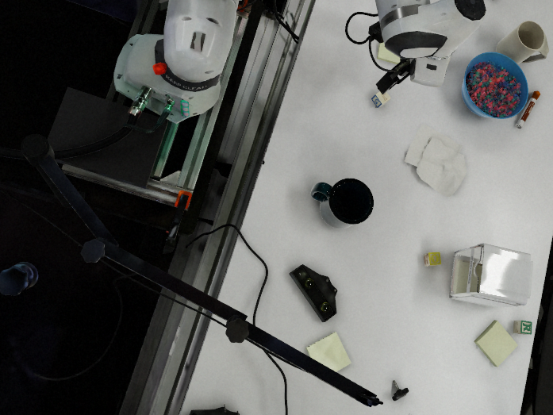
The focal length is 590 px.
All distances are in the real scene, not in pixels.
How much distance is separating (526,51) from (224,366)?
1057 millimetres

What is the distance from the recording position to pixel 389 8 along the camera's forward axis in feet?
3.465

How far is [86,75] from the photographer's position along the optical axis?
1307mm

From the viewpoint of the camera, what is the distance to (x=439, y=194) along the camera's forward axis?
144.3 cm

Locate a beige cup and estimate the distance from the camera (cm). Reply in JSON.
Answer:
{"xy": [516, 49], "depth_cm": 148.5}

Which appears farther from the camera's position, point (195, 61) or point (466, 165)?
point (466, 165)

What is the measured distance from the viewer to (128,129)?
120.1cm

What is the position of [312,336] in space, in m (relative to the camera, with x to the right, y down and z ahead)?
(0.079, 0.287, 1.307)

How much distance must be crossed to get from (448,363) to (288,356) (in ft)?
2.114

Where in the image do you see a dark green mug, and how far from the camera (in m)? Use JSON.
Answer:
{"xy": [339, 208], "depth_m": 1.365}

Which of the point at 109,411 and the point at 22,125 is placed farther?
the point at 109,411

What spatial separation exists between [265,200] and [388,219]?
0.981 ft

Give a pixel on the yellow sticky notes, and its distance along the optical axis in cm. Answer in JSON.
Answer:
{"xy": [491, 337], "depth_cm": 137.7}

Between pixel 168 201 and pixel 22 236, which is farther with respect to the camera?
pixel 22 236

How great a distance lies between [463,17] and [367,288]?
2.052ft

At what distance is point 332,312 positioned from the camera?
1.306 metres

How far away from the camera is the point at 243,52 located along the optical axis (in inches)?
55.01

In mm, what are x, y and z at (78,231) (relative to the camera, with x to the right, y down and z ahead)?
(-665, 80, 2001)

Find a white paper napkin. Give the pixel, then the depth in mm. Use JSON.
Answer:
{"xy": [435, 172], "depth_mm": 1443}

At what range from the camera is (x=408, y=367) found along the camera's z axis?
133.8 cm

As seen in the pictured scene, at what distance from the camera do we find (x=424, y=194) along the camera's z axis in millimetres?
1434
